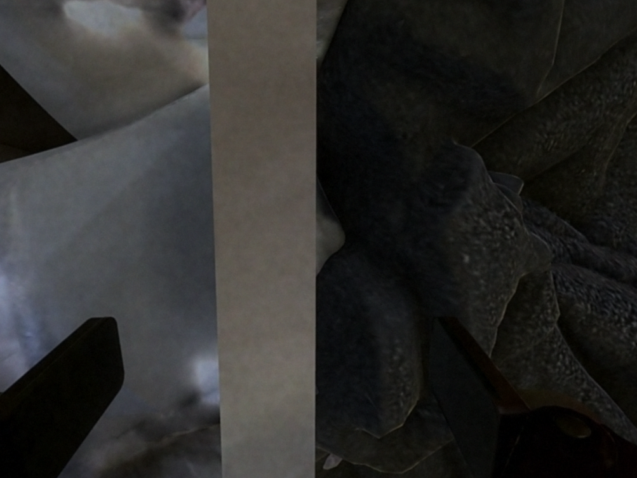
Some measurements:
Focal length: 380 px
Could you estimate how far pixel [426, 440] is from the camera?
21.0 cm
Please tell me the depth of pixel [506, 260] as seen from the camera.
18.2 cm
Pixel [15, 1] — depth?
17.4 cm
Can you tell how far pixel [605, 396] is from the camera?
23.1 cm
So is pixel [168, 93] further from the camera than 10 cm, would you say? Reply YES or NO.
YES
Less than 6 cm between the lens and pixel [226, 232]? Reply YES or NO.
NO
